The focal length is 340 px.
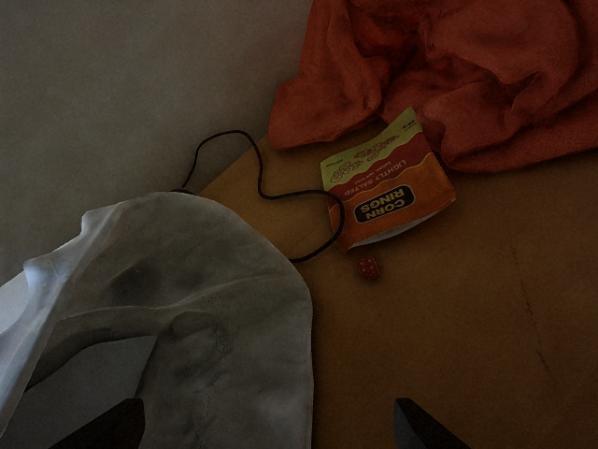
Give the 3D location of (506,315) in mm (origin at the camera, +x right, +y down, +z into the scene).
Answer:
(154, 68, 255)

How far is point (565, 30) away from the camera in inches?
10.73

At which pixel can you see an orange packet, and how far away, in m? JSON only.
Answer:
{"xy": [383, 185], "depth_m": 0.336}

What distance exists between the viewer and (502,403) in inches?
9.04

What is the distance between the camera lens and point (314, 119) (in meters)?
0.429

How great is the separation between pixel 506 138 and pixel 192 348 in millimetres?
353

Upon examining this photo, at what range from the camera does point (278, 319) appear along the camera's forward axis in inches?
12.63

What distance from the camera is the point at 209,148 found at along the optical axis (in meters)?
0.531

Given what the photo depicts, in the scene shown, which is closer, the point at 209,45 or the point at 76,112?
the point at 76,112

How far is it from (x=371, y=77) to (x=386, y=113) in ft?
0.152

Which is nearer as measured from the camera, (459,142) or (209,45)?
(459,142)

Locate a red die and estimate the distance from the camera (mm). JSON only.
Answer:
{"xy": [371, 269], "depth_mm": 305}

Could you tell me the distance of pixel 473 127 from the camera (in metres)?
0.305

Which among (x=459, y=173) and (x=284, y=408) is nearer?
(x=284, y=408)

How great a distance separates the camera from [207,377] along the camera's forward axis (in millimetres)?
320

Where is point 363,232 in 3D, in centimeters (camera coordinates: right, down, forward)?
(6.1, 0.8, 32.6)

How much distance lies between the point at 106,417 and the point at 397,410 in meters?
0.074

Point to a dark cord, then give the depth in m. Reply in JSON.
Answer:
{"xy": [322, 192], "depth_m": 0.372}

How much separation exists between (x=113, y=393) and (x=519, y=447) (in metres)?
0.345

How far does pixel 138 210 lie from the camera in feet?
0.663
